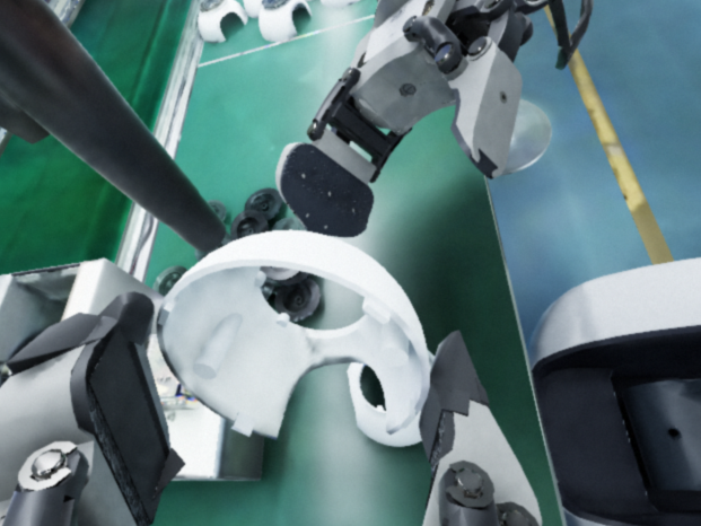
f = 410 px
**Question:** Work out how far the empty housing located at (233, 345) is from the camera's viewpoint. Roughly is fine.
**Answer:** Approximately 6 inches.

**Question:** Given the surface at (91, 280) and the surface at (199, 507), return the one closer to the camera.
**Answer:** The surface at (91, 280).

**Question:** quick q: the surface at (695, 229) farther from cam than the surface at (454, 244)?
**Answer:** Yes.

**Question:** Give me the range from the camera to the surface at (479, 180). Roughly is fine.
**Answer:** Approximately 15 inches.

**Question:** what is distance of the surface at (586, 456) to the camera
Roughly is fine.
**Answer:** Approximately 31 inches.

